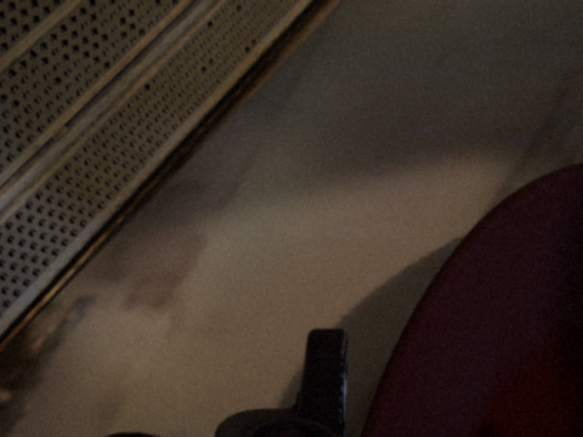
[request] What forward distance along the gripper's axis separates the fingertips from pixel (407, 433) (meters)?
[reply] about 0.021 m
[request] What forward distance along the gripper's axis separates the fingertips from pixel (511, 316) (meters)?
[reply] about 0.063 m
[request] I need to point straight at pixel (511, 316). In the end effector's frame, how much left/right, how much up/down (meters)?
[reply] right 0.009 m, then down 0.014 m
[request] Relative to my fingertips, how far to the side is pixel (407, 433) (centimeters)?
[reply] left 1.9 cm
